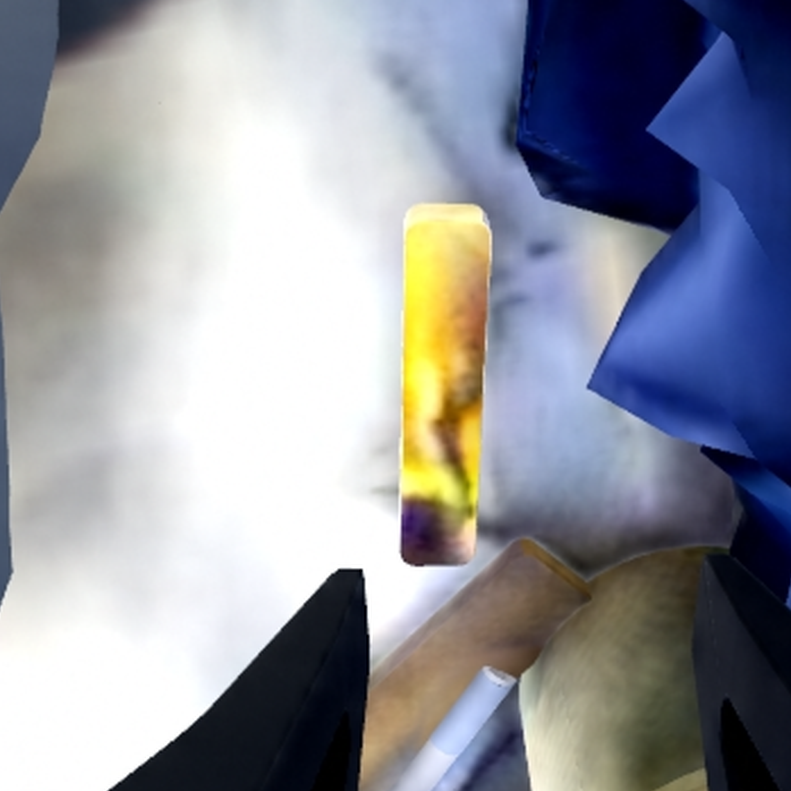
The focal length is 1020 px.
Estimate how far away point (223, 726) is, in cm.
7.7
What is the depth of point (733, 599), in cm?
9.6
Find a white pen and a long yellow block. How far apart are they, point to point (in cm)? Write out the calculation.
White pen: pixel (477, 696), depth ≈ 26.2 cm
Long yellow block: pixel (452, 404), depth ≈ 22.5 cm
Gap in the image plane ≈ 7.8 cm
Depth gap = 26.2 - 22.5 = 3.7 cm
Distance = √(gap in the image plane² + depth gap²) = √(7.8² + 3.7²) = 8.6 cm
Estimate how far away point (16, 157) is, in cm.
12.9
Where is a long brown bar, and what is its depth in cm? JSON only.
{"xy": [520, 631], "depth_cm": 25.8}
